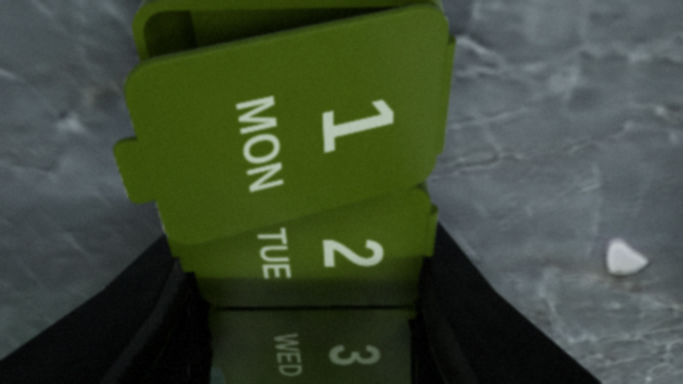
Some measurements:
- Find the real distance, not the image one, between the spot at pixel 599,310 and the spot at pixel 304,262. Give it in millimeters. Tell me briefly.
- Roughly 102 mm.
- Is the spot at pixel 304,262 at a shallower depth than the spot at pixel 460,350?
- no
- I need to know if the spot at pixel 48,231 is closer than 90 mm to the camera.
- no
